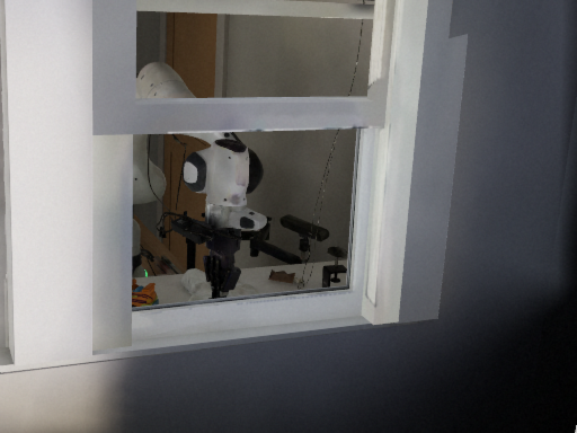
- Let me know the depth of the black clamp seen at (338, 253). Give it in feet. Round it.
- roughly 7 ft
- Please tell me the depth of point (557, 289) as seen from the camera. Give it in feet. Round it.
- roughly 7 ft
- Guess how far point (60, 27) is from the lens. Give it in feet. Round it.
- roughly 5 ft
- For this photo, is point (254, 89) or point (538, 232) closer to the camera?
- point (538, 232)
